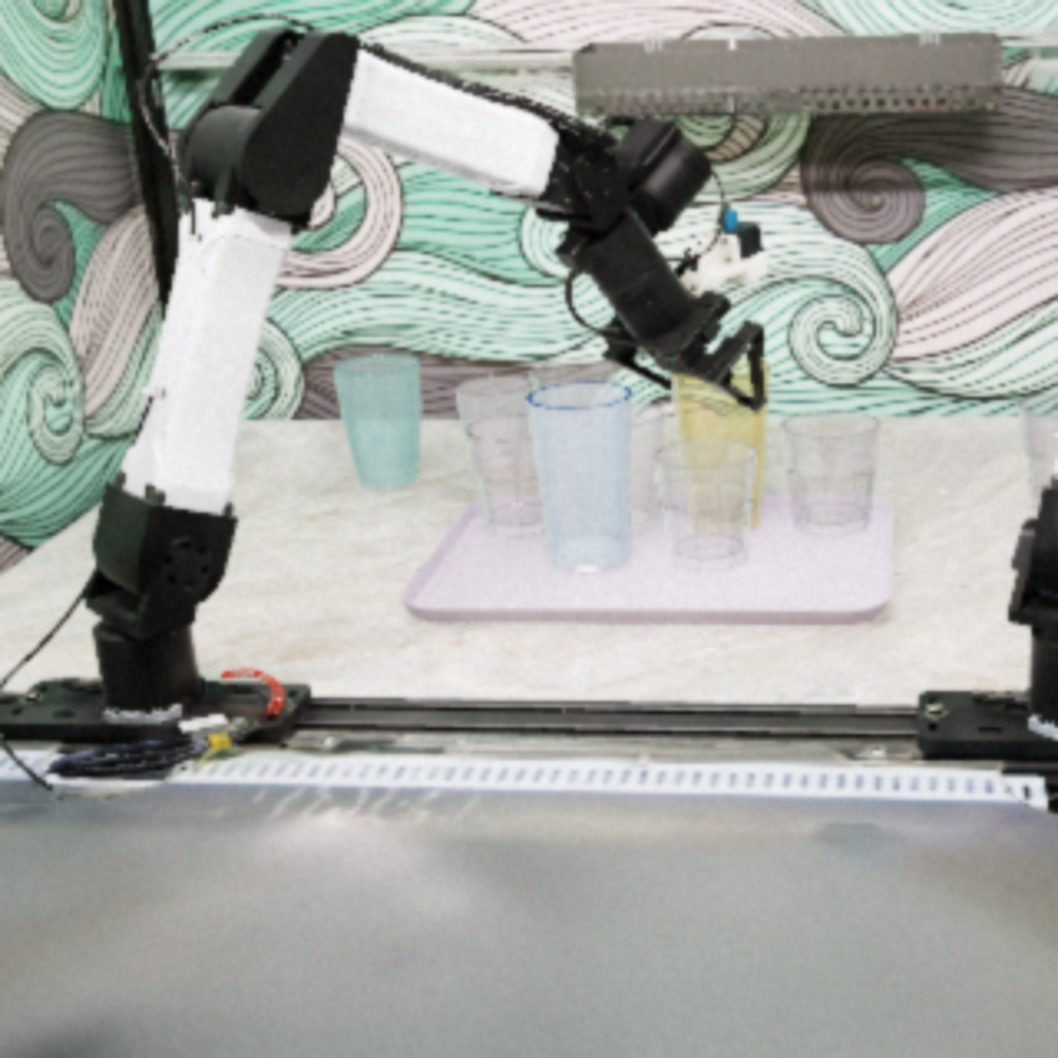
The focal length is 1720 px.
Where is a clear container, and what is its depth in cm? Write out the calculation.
Location: (841, 454)
Opposite edges: (787, 472), (875, 472)
Size in pixels = 875 - 787 = 88 px
Real size ≈ 7.3 cm
Distance from the camera = focal length × real size / size in pixels = 1720 × 7.3 / 88 = 142.7 cm
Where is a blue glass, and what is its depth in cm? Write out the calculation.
Location: (576, 527)
Opposite edges: (578, 381), (578, 571)
Size in pixels = 571 - 381 = 190 px
Real size ≈ 15.8 cm
Distance from the camera = focal length × real size / size in pixels = 1720 × 15.8 / 190 = 143.0 cm
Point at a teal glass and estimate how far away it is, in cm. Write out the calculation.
Location: (371, 398)
Opposite edges: (376, 354), (376, 488)
Size in pixels = 488 - 354 = 134 px
Real size ≈ 13.3 cm
Distance from the camera = focal length × real size / size in pixels = 1720 × 13.3 / 134 = 170.7 cm
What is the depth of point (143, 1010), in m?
0.844
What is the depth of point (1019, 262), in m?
1.779
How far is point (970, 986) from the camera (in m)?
0.836
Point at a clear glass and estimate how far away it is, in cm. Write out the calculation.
Location: (709, 514)
Opposite edges: (662, 505), (753, 505)
Size in pixels = 753 - 662 = 91 px
Real size ≈ 7.3 cm
Distance from the camera = focal length × real size / size in pixels = 1720 × 7.3 / 91 = 138.0 cm
